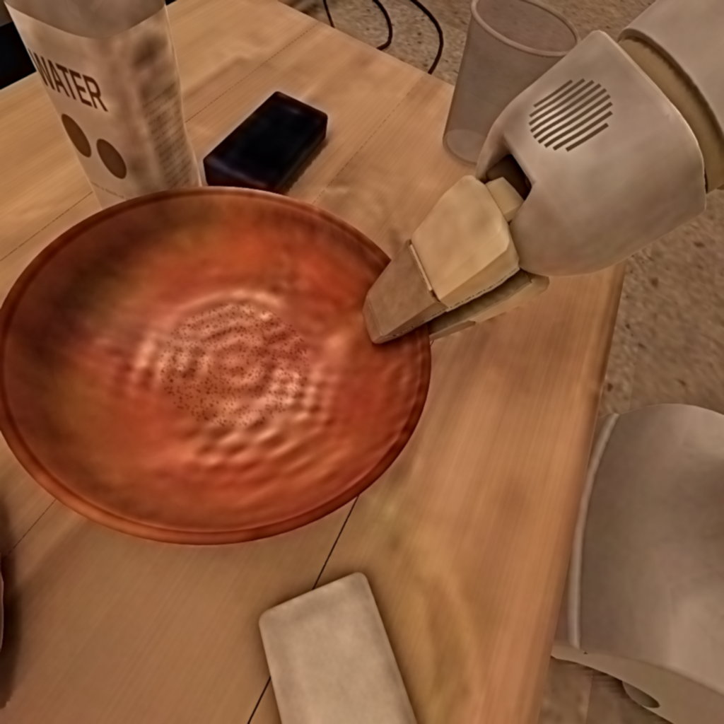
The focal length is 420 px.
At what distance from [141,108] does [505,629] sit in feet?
1.208

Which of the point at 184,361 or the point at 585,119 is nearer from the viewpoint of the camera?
the point at 585,119

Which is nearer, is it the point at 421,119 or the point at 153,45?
the point at 153,45

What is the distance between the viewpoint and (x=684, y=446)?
56.8 cm

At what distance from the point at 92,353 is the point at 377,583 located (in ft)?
0.695

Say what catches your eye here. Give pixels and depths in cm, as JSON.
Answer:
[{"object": "reddish-brown bowl", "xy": [186, 322], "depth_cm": 26.1}, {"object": "dark rectangular block", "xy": [271, 160], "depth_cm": 37.8}, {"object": "white rectangular block", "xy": [314, 672], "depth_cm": 21.6}]

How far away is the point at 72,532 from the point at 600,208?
0.312 m

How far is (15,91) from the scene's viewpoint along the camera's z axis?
0.398 metres

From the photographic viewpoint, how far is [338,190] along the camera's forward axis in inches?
16.34

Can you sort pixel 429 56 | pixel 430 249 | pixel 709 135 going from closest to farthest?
1. pixel 709 135
2. pixel 430 249
3. pixel 429 56

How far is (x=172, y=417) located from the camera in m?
0.232

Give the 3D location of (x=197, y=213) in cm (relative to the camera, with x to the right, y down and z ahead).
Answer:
(-10.4, -9.4, 26.9)

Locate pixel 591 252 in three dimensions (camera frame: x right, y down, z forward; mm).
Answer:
(102, -49, 189)

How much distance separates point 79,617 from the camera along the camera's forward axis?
0.225 m

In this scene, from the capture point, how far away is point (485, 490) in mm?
299

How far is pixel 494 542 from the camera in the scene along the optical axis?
0.929 ft

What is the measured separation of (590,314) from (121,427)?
0.391 meters

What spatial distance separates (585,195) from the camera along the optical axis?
0.165 meters
